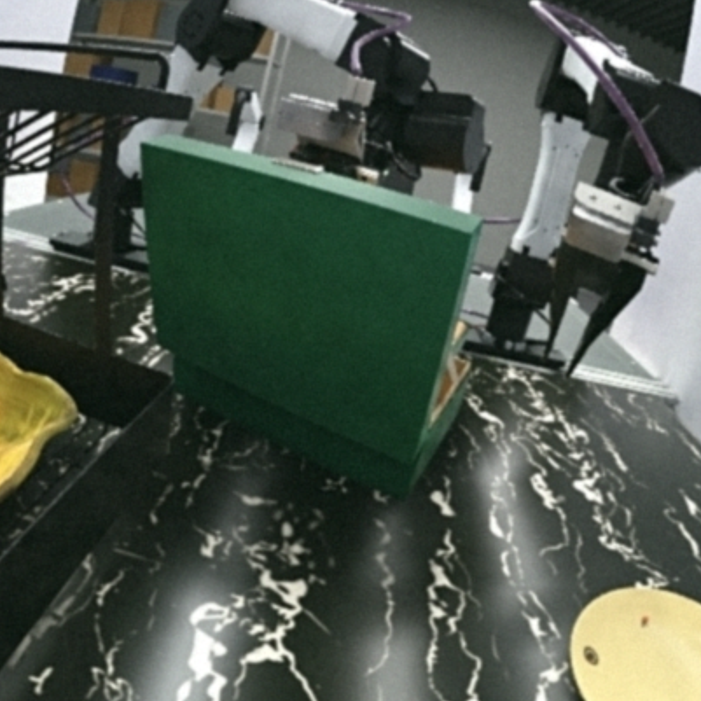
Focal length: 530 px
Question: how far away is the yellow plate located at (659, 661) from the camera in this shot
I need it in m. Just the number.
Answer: 0.266

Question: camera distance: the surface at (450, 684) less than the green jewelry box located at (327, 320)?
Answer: yes

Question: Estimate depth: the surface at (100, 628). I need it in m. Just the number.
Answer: 0.230

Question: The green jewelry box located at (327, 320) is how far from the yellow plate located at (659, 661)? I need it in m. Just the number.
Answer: 0.312

